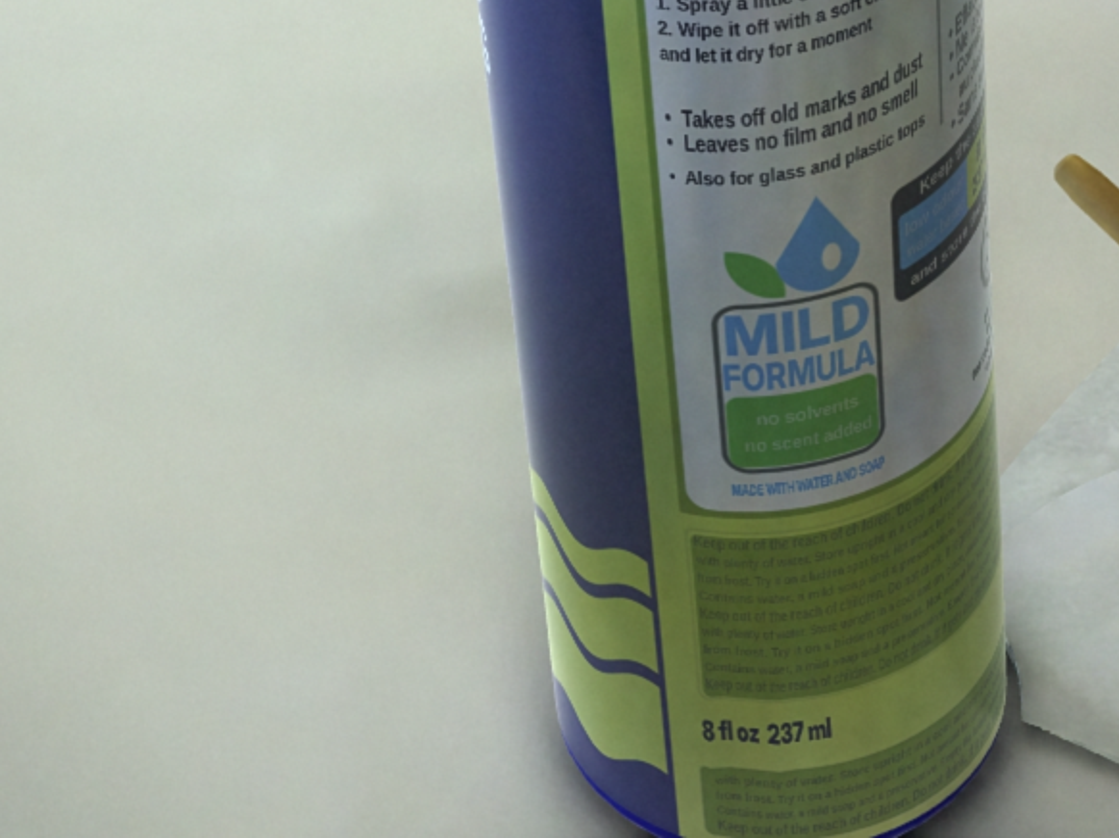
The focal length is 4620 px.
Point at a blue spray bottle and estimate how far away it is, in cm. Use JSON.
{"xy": [708, 172], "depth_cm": 44.0}
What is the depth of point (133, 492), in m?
0.559
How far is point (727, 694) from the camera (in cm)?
48.4
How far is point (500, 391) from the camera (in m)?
0.567
